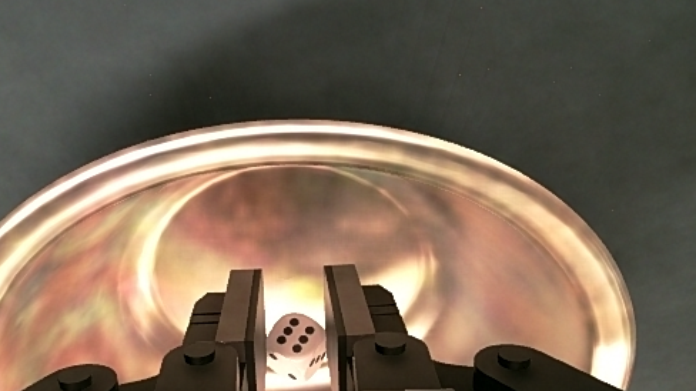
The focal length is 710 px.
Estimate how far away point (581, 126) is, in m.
0.157
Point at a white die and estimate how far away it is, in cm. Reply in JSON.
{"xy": [295, 357], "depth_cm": 15.5}
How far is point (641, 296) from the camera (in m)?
0.191
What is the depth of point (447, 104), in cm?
15.2
